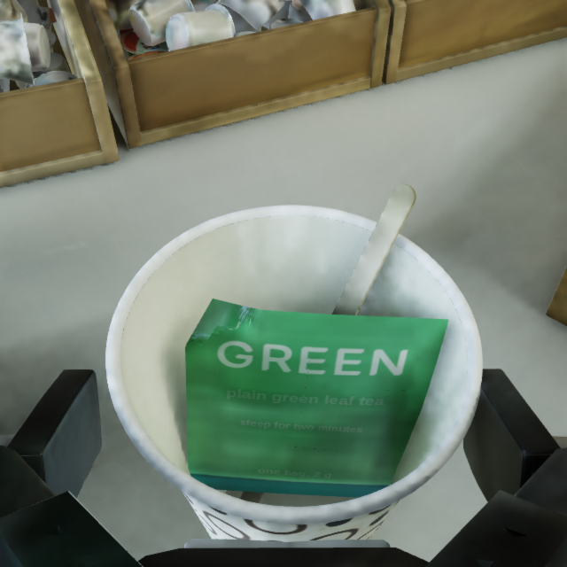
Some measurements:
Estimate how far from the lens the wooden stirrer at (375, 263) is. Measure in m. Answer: 0.177 m
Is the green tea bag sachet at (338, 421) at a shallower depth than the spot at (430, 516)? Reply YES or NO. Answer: YES
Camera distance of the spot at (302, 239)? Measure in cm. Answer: 19.1 cm
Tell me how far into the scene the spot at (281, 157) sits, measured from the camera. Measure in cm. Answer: 38.6 cm
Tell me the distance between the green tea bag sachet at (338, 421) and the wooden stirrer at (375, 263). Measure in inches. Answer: 1.7 in
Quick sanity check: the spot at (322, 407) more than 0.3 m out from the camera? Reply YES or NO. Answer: NO
